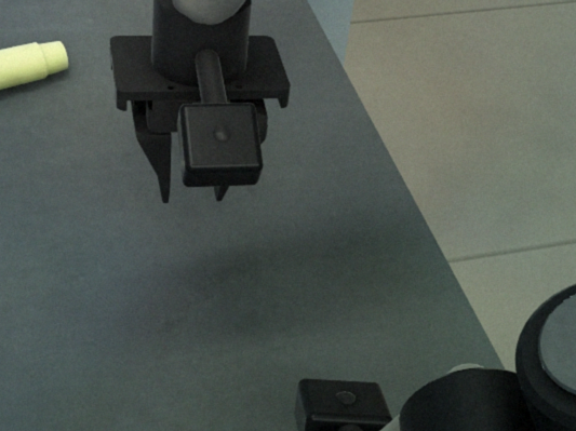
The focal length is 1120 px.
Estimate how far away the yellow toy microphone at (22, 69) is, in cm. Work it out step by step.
True size ~ 3.1 cm
Edge pixels: (17, 46), (26, 82)
Size in pixels = sqrt((26 - 17)**2 + (82 - 46)**2) = 37 px
Depth = focal length * true size / size in pixels = 1120 * 3.1 / 37 = 93.8 cm
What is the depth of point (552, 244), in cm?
188.6
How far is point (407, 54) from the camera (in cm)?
216.1
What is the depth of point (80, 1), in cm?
102.9
